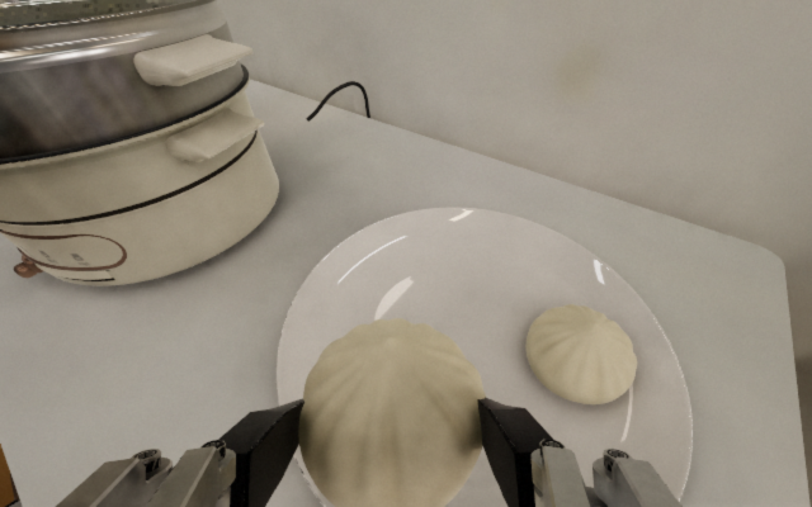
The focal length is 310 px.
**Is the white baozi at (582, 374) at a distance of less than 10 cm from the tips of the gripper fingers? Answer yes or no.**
no

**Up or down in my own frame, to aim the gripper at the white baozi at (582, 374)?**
You'd move down.

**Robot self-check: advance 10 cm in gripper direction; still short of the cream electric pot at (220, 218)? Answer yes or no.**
yes

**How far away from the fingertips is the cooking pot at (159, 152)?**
Around 11.4 in, I'd say.

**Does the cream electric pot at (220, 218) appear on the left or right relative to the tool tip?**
Looks like left.

